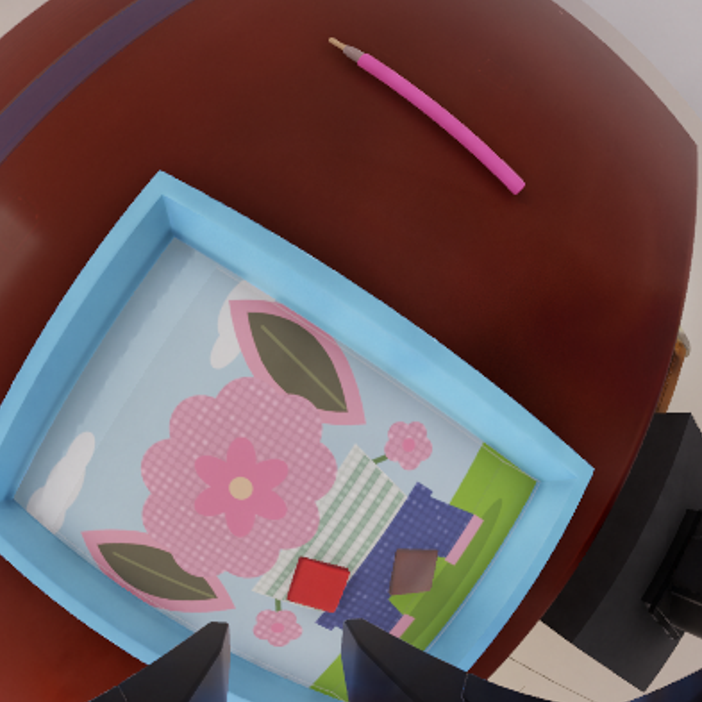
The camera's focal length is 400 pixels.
> Which is nearer to the camera, would you say: the red square block @ (324, 588) or the pink pen @ (447, 118)?
1: the pink pen
2: the red square block
2: the red square block
> the depth at the point at (631, 509)?
1: 24.3cm
2: 47.8cm
3: 34.1cm
4: 17.3cm
4: 17.3cm
> Give me the depth of the point at (495, 599).
1: 11.6cm
2: 7.2cm
1: 11.6cm
